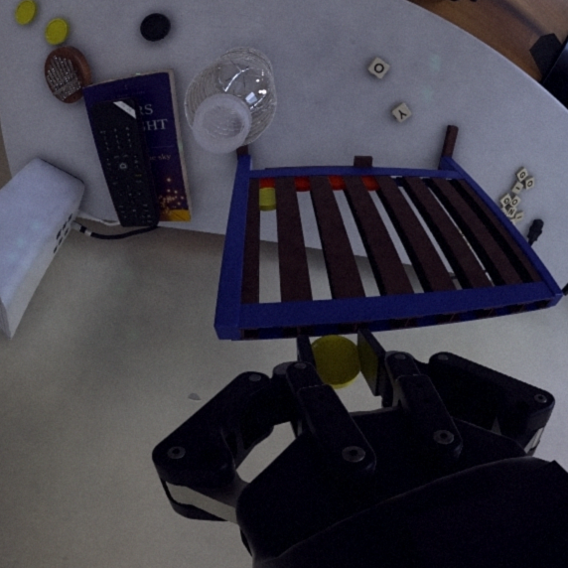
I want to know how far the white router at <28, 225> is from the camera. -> approx. 0.252 m
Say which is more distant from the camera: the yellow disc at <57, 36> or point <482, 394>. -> the yellow disc at <57, 36>
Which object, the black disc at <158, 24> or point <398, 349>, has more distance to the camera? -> point <398, 349>
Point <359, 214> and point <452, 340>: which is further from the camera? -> point <452, 340>
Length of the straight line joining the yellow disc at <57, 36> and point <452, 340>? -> approx. 0.722 m
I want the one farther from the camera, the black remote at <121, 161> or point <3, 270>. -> the black remote at <121, 161>
